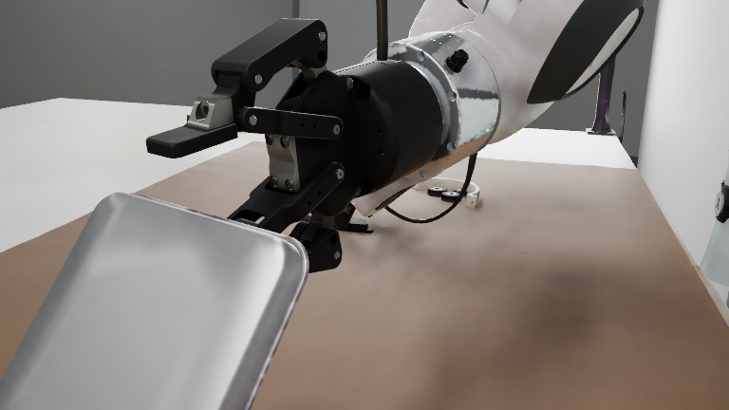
line length the spot at x=286, y=399 to the spot at x=478, y=121 (mm) = 263
camera depth of the spot at x=610, y=48 (mm) = 466
estimated depth of the spot at x=286, y=399 (mm) = 558
lens-to-spot at x=144, y=250 distance (mm) = 342
the spot at x=327, y=169 observed depth (mm) = 389
